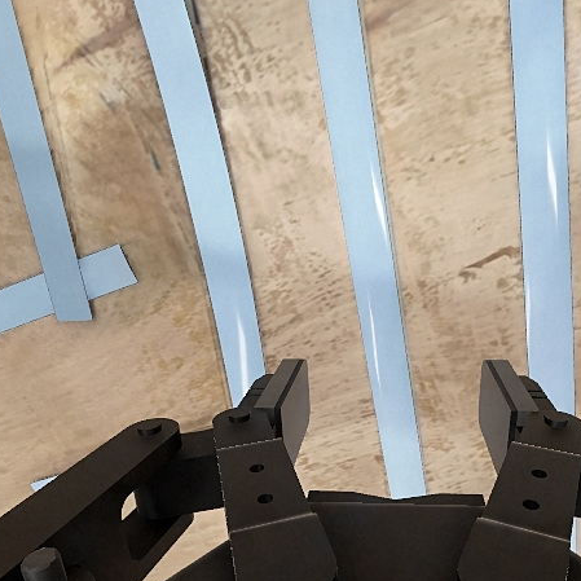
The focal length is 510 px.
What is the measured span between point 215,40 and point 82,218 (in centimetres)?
18.6

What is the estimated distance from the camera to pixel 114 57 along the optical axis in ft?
1.47

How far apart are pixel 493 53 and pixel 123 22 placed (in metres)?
0.28

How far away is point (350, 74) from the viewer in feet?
1.34

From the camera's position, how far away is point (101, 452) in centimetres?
10.4

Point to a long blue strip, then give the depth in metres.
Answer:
(550,155), 0.391 metres

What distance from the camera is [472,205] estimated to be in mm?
415

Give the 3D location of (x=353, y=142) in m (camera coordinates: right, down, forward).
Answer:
(0.052, -0.112, 0.419)

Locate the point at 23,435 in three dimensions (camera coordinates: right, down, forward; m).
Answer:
(-0.275, 0.156, 0.555)

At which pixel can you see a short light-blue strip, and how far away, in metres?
[12,97], 0.469 metres

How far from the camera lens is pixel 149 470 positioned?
0.10 m

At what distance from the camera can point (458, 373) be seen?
1.467ft

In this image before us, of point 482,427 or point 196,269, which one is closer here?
point 482,427

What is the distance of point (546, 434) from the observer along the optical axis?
96mm

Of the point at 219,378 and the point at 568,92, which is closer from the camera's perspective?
the point at 568,92

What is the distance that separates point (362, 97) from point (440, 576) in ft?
1.30

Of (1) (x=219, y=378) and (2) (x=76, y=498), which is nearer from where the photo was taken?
(2) (x=76, y=498)

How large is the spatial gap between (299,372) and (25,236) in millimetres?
432

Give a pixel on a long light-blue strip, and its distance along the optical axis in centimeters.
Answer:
(171, 16), 42.1 centimeters

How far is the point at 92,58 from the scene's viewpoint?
1.484 feet
